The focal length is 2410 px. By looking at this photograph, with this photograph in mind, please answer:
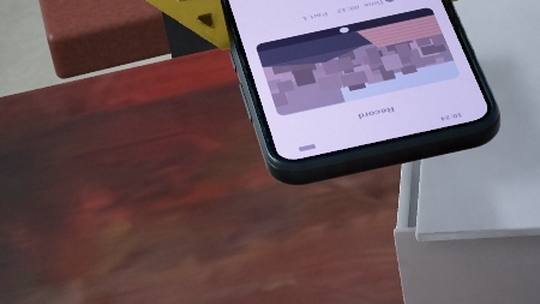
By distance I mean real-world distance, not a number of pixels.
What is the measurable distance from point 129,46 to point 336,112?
91.0 centimetres

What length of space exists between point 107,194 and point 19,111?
0.080m

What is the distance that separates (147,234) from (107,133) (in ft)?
0.248

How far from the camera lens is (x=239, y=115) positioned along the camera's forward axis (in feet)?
3.523

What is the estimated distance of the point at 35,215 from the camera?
1041 millimetres

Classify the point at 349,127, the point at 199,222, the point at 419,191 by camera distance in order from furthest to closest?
the point at 199,222, the point at 419,191, the point at 349,127

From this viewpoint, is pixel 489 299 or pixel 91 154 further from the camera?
pixel 91 154

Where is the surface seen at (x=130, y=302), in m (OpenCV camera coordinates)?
(-0.057, 0.062, 0.988)

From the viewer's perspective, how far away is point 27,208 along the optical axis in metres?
1.045

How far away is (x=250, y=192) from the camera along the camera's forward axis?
1.031m

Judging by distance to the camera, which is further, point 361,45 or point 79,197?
point 79,197

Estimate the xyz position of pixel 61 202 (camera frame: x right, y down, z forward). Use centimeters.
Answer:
(-9.1, 2.2, 104.5)

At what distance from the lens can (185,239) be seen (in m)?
1.013

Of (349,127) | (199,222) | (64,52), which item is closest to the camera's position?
(349,127)

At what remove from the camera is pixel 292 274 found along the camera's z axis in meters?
0.986

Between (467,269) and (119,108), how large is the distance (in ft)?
1.042

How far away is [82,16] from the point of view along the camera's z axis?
166.5 cm

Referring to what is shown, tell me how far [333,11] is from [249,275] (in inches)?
8.17

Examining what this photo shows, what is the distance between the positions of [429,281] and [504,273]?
26mm

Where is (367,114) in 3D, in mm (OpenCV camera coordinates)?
(31, -12, 765)

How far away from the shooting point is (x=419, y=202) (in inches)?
31.83

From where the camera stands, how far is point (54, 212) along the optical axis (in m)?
1.040

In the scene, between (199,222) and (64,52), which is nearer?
(199,222)
